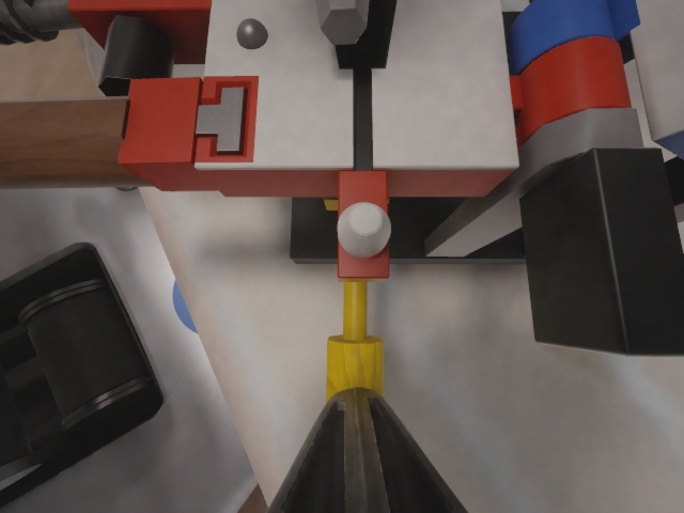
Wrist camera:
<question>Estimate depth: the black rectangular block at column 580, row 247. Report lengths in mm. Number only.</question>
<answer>51</answer>
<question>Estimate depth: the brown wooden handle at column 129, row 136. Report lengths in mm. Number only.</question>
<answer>64</answer>
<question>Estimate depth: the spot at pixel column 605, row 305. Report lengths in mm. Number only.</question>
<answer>46</answer>
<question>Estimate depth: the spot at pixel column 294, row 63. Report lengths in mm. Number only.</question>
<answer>66</answer>
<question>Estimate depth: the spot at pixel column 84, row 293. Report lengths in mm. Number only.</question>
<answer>355</answer>
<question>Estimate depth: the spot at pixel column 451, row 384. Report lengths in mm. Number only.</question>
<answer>149</answer>
